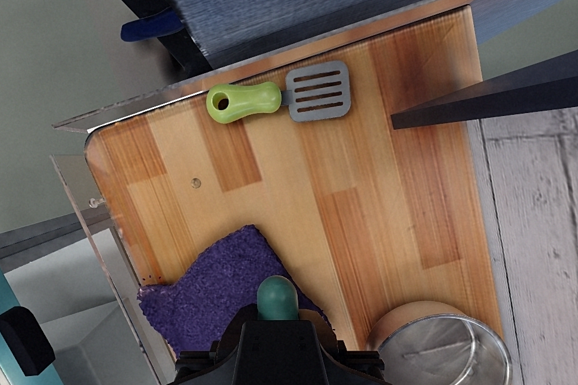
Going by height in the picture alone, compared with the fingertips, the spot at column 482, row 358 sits lower.
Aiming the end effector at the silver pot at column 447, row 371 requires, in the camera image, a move down.
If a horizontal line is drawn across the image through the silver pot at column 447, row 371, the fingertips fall above it.
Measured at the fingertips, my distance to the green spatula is 134 mm.
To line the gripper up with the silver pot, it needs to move 134 mm to the right.
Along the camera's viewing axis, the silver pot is 231 mm out.
